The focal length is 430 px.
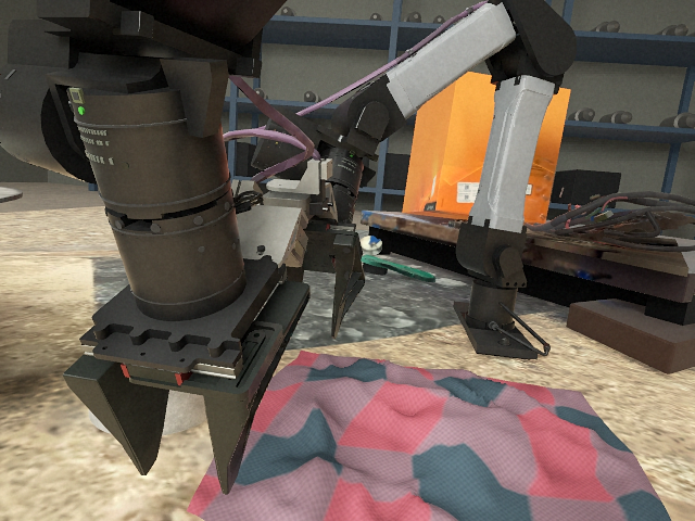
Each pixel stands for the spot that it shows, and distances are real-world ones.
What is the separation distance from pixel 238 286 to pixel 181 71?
0.105 meters

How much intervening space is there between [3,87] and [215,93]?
0.126 m

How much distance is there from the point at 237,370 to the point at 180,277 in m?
0.050

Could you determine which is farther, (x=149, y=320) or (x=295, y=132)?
(x=295, y=132)

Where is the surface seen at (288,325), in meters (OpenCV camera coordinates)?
(-0.033, 0.036, 0.242)

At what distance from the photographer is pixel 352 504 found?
0.849 ft

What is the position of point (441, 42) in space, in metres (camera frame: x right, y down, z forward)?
(0.110, -0.255, 0.506)

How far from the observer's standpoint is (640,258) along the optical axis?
583 mm

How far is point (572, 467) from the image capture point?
31.8 cm

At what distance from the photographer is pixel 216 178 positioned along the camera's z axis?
0.191 metres

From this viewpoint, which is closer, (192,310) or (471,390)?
(192,310)

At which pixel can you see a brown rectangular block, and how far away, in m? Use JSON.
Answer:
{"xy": [622, 317], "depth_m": 0.616}

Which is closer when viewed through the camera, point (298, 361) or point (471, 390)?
point (471, 390)

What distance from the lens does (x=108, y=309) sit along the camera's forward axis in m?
0.218

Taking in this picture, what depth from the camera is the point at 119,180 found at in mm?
174

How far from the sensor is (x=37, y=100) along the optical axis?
0.620 ft

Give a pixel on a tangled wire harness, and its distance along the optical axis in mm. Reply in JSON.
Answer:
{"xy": [683, 199], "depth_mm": 831}

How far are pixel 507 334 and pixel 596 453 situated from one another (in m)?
0.232

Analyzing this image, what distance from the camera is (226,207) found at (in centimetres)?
20.1
